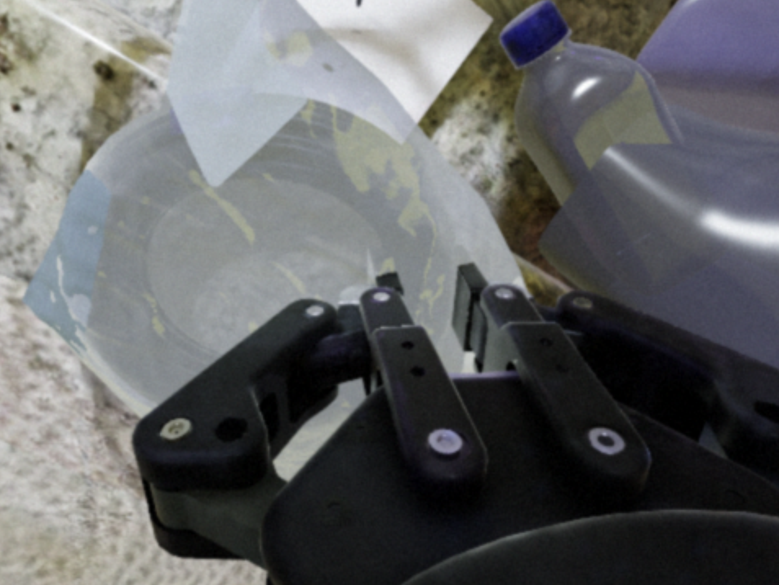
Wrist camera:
For a straight-on approach to the clear bottle seen at column 569, row 80, what lateral and vertical repositioning does the gripper need first in m?

0.093 m right, 0.061 m up

Tell me the along-axis distance from the gripper's tips to the clear bottle seen at column 569, row 80. In m, please.

0.097 m

